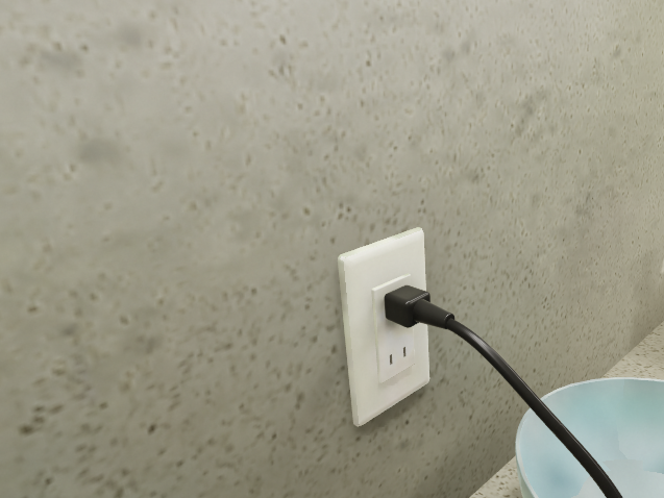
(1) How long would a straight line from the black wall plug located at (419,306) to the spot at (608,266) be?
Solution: 349 mm
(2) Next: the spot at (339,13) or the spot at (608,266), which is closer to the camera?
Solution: The spot at (339,13)
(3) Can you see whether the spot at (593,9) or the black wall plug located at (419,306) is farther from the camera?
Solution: The spot at (593,9)
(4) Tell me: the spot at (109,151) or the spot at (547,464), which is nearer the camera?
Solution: The spot at (109,151)
